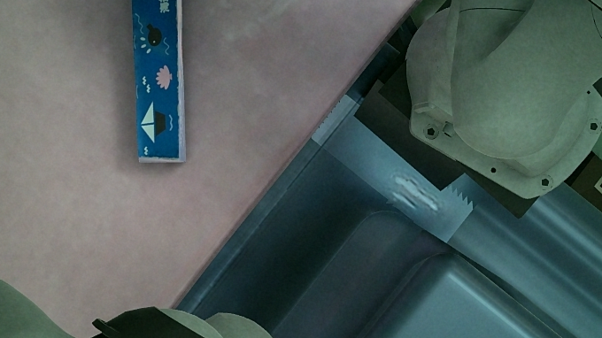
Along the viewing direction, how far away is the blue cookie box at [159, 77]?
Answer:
249 centimetres
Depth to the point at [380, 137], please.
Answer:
288 centimetres
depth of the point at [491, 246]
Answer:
291 centimetres
